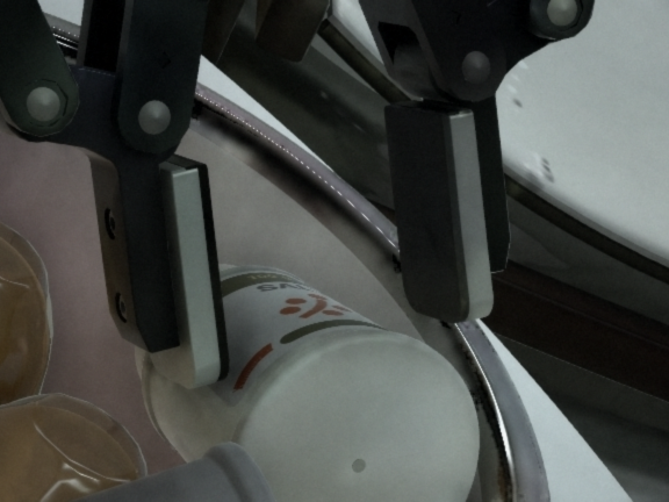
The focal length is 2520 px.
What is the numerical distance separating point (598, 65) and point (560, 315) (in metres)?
0.146

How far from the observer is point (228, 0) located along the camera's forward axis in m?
1.064

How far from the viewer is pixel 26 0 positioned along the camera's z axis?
38.0 centimetres

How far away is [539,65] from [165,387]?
0.764 meters

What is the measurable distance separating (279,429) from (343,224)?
7.5 centimetres

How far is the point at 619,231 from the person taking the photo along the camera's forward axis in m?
1.058

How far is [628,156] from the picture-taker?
1144 mm

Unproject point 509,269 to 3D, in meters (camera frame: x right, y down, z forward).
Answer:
(0.080, 0.008, 1.151)

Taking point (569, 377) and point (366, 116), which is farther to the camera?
point (366, 116)

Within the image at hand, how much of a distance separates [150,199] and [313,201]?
0.075 metres

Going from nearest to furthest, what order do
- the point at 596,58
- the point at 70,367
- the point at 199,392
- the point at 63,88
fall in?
the point at 63,88, the point at 199,392, the point at 70,367, the point at 596,58

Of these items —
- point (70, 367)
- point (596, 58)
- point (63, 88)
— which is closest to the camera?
point (63, 88)

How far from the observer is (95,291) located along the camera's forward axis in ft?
1.585

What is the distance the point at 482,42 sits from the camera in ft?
1.364

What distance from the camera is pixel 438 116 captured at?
0.415 metres

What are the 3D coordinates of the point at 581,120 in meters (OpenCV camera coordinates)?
(0.113, -0.060, 1.149)

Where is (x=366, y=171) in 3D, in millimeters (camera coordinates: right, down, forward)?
(18, -44, 1389)

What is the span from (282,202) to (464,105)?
0.204 ft

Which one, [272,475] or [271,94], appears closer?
[272,475]

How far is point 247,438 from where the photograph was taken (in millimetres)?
398

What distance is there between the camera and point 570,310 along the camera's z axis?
3.773 feet

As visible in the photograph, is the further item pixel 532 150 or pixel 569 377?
pixel 569 377

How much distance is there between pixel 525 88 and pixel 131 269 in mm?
751
